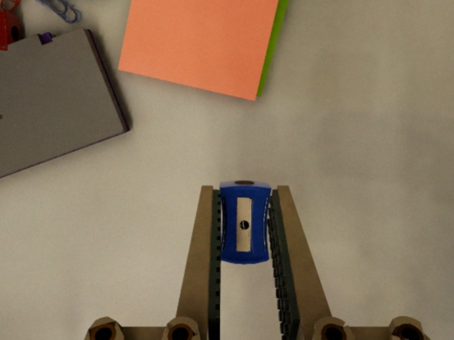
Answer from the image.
Q1. What lateral correction lines the TCP up with the grey case @ (29,99) (centimeters)?
A1. left: 11.0

Q2. Robot self-check: advance 5 centimeters in gripper direction; still short of the grey case @ (29,99)?
A2. yes

Q3. what's the forward distance to the blue-grey paper clip @ (48,2) from the fingertips along the approach axis
I need it in centimeters. Just the number.
A3. 10.7

